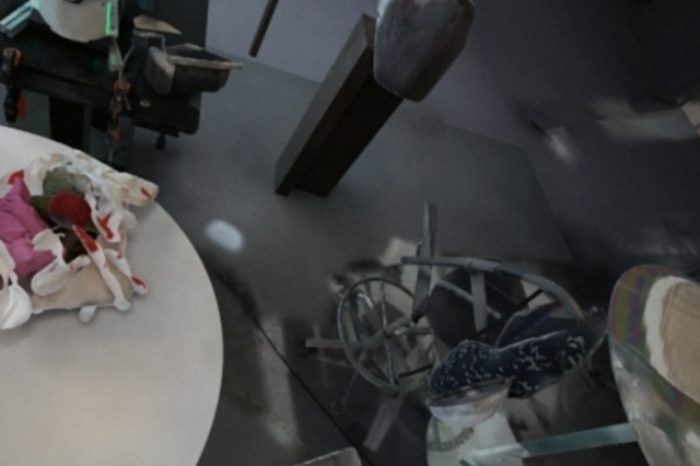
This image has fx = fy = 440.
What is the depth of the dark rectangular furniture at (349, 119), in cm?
197.4
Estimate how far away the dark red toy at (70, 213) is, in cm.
84.0
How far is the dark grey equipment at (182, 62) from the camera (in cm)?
112.8
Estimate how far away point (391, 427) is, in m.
1.95
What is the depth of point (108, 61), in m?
1.09
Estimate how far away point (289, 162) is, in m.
2.14
